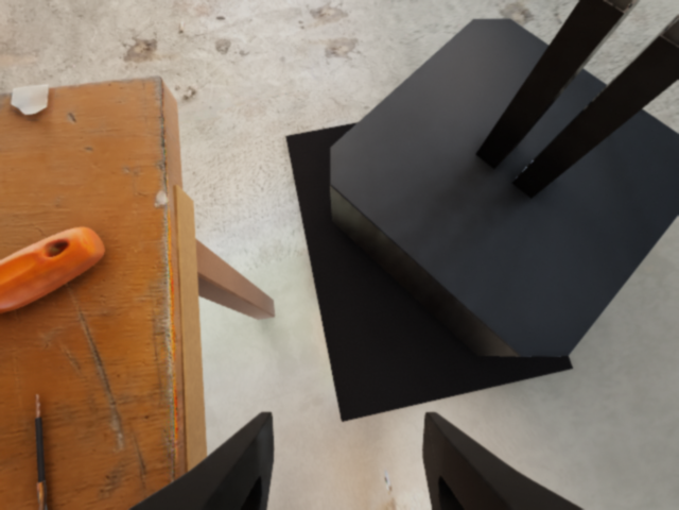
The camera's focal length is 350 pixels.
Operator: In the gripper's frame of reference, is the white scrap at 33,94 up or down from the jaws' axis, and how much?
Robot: up: 11.5 centimeters
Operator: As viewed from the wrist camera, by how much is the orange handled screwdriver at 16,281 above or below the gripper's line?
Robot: up: 1.0 centimeters
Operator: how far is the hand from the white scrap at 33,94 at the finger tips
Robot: 30.1 centimeters
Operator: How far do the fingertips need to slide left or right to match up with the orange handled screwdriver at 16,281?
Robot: left: 17.2 centimeters
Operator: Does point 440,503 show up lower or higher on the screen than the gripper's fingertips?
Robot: lower
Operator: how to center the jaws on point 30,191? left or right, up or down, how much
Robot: left: 19.8 centimeters, up: 5.2 centimeters
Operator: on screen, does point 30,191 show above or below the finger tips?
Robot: above
